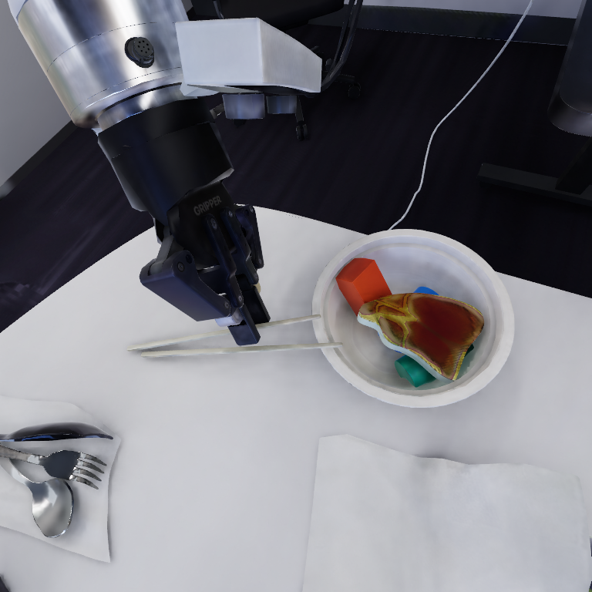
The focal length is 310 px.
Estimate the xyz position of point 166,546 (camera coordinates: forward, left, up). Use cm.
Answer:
(25.4, 10.5, -20.3)

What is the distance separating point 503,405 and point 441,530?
4.40 inches

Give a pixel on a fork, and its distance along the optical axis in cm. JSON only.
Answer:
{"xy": [61, 467], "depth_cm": 28.8}

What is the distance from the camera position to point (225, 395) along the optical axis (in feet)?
0.991

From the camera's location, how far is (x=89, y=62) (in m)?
0.153

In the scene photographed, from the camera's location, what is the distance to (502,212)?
3.996 ft

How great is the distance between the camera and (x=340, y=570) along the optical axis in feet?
0.759

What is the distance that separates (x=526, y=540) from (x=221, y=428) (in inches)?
9.04

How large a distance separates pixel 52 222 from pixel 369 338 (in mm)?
1842

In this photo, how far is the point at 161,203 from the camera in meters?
0.190

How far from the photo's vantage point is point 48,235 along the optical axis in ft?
4.983

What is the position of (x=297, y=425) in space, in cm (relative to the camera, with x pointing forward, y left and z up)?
(28.1, -0.1, -11.6)

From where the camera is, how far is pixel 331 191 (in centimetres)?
138.8

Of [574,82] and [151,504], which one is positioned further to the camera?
[151,504]

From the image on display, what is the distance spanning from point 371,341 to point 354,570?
6.91 inches

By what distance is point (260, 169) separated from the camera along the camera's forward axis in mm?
1515

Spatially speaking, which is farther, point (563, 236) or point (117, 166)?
point (563, 236)

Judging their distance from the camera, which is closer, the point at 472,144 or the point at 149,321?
the point at 149,321

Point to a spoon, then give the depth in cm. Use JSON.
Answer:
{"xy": [48, 510], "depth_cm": 27.5}

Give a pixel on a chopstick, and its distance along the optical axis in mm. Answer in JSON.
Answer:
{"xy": [220, 332], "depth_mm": 289}
